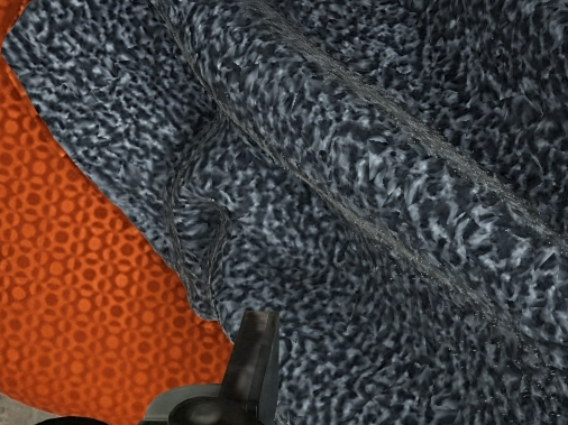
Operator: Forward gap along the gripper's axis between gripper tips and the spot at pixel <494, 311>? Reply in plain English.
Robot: Around 7.8 inches forward.
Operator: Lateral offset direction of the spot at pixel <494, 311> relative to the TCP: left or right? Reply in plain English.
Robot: Going by the photo, right.
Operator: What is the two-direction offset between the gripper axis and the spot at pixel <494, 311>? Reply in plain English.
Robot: You'd move 2.0 inches right and 3.4 inches down.
